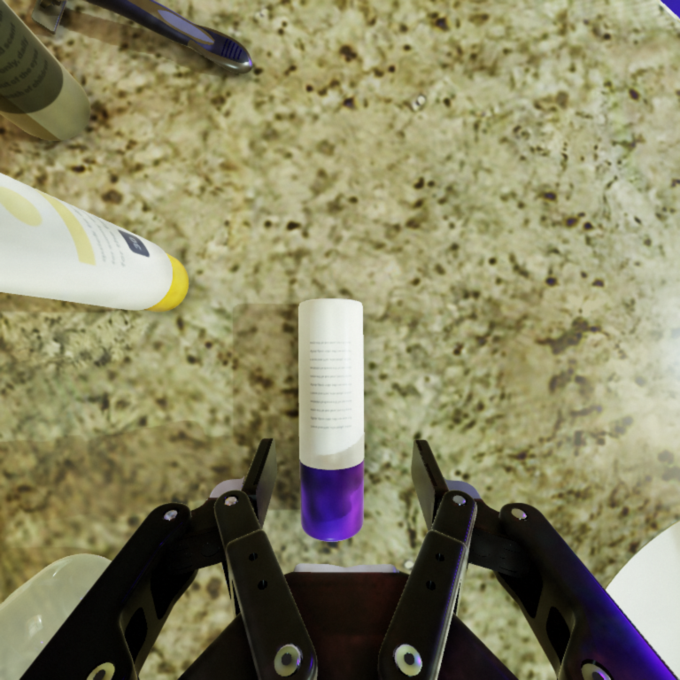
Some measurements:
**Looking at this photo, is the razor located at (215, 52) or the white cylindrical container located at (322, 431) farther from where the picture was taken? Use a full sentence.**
In this photo, of the razor located at (215, 52) and the white cylindrical container located at (322, 431), the more distant one is the razor.

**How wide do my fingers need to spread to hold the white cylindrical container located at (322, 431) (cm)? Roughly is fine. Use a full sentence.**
The white cylindrical container located at (322, 431) has a width of 3 centimetres.

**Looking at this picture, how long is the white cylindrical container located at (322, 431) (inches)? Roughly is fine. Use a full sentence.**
In the real world, the longest dimension of the white cylindrical container located at (322, 431) is about 3 inches.

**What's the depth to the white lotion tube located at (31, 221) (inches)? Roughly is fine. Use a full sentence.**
Relative to the camera, the white lotion tube located at (31, 221) sits at a depth of 4 inches.

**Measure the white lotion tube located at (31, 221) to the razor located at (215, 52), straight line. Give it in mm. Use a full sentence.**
The white lotion tube located at (31, 221) and the razor located at (215, 52) sit about 156 millimetres from each other.

